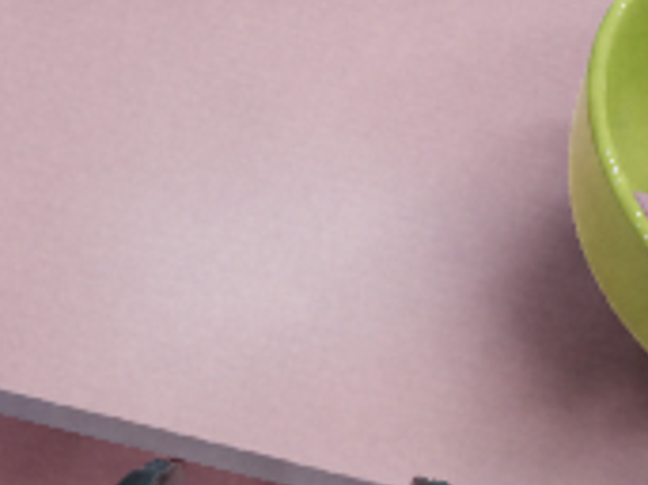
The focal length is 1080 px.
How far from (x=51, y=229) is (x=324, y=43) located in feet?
0.282

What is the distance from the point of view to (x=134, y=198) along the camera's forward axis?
24.5cm

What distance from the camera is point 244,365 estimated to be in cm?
23.0

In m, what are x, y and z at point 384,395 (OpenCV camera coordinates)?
(0.013, 0.033, 0.231)

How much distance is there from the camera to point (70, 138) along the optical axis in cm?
25.1

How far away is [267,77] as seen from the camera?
0.268 metres

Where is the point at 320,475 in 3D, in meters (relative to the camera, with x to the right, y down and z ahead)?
(-0.001, 0.048, 0.224)

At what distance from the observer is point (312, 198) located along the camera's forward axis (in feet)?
0.829

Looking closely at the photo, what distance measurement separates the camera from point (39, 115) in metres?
0.253

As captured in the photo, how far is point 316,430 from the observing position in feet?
0.738

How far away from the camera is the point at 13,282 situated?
0.758 feet

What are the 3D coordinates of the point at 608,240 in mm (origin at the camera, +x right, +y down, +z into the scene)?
(53, 0, 201)

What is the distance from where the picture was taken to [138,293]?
0.234 metres
